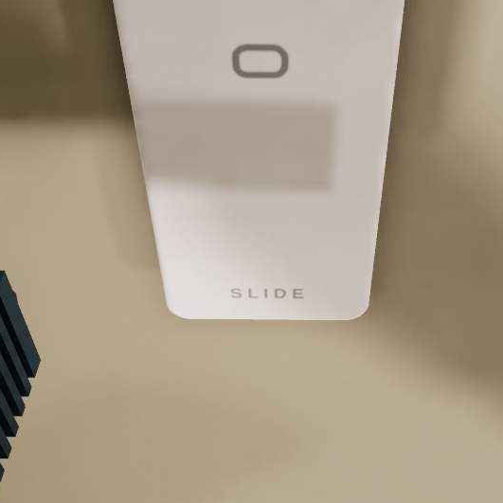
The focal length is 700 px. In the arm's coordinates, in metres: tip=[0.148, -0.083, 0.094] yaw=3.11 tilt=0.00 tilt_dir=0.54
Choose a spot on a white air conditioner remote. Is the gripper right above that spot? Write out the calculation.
White air conditioner remote: pixel (241, 227)
Spot straight below the gripper: (279, 156)
Offset right in the image ≈ -0.009 m
Offset up in the image ≈ -0.021 m
Image right, in the arm's axes = (cos(yaw), sin(yaw)) = (cos(3.11), sin(3.11)) = (-1.000, 0.032)
Image up, in the arm's axes = (-sin(yaw), cos(yaw)) = (-0.032, -1.000)
Move = offset right × image right + offset up × image up = -0.009 × (-1.000, 0.032) + (-0.021) × (-0.032, -1.000) = (0.010, 0.021) m
New position = tip + move = (0.148, -0.083) + (0.010, 0.021) = (0.158, -0.062) m
Length of the move = √(0.010² + 0.021²) = 0.023 m
Lined up (within 0.02 m)? 0.023 ≥ 0.02, so no
